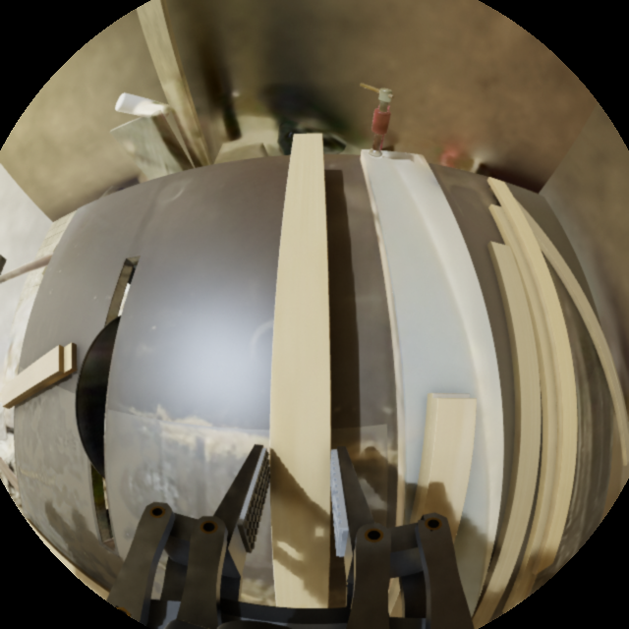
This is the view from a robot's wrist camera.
<question>Side offset from my fingertips to the short offcut @ (47, 371)?</question>
<answer>31.8 cm left</answer>
<question>What up/down adjustment of the end effector, in its own frame, centers it on the short offcut @ (47, 371)?</question>
<answer>0.8 cm up</answer>
<question>Say the depth of the short offcut @ (47, 371).</question>
<answer>16.2 cm</answer>
